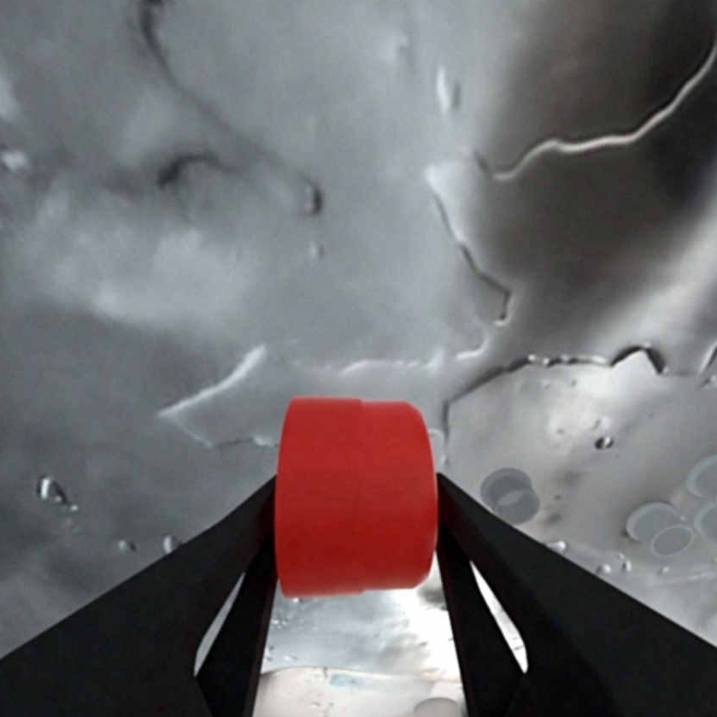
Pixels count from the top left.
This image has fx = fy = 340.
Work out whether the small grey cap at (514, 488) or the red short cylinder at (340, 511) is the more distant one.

The small grey cap.

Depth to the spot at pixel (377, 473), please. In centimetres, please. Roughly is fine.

8 cm.

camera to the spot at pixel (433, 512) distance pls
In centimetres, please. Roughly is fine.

8 cm.

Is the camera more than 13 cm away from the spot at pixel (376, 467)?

No.

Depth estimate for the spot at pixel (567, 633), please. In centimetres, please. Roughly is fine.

4 cm.

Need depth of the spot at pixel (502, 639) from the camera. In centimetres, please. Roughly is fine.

7 cm.

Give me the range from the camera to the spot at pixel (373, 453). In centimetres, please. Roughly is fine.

9 cm.

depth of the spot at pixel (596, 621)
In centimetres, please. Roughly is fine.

4 cm.

